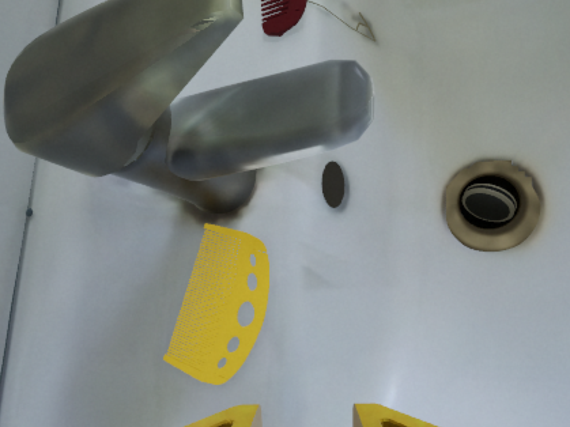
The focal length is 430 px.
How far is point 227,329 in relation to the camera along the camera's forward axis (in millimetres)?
242

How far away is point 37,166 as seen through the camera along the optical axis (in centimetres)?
24.0

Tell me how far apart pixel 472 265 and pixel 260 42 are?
0.215m

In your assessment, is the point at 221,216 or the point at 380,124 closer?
the point at 221,216

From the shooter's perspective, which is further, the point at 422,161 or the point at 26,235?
the point at 422,161

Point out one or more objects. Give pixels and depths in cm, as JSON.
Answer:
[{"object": "brass sink drain", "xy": [510, 233], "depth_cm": 29.8}, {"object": "yellow comb", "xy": [237, 293], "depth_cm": 24.4}, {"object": "dark red comb", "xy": [285, 19], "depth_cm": 26.1}]

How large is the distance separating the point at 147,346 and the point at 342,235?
0.448ft

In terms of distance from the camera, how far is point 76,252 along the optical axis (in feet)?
0.794

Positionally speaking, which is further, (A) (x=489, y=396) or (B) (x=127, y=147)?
(A) (x=489, y=396)

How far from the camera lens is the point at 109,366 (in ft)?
0.807

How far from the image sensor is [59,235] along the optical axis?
23.8 cm

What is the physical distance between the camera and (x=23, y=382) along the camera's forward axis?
8.78 inches

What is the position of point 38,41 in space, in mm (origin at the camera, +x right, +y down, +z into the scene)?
(-86, -61, 156)

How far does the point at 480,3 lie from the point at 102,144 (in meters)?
0.298

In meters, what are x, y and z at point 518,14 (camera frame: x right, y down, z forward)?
(0.173, -0.147, 0.305)

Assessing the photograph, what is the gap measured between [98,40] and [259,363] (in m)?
0.174

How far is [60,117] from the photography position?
0.143m

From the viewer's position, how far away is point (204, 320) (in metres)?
0.251
